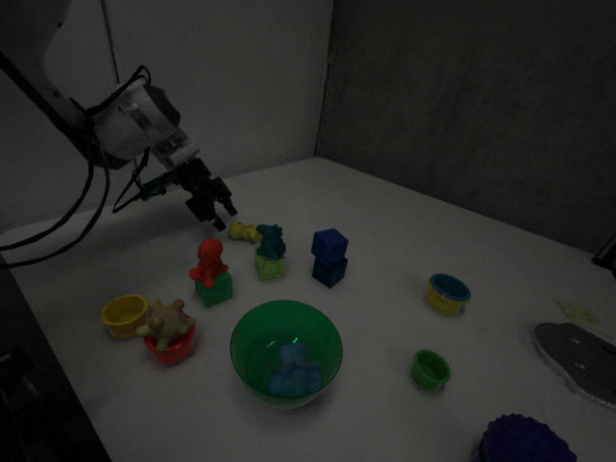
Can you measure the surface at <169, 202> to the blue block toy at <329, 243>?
Roughly 54.4 cm.
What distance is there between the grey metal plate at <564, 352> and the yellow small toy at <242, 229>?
Roughly 70.9 cm.
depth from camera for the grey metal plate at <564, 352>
Roughly 50.0 cm.
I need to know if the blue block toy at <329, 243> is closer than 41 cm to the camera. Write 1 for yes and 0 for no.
0
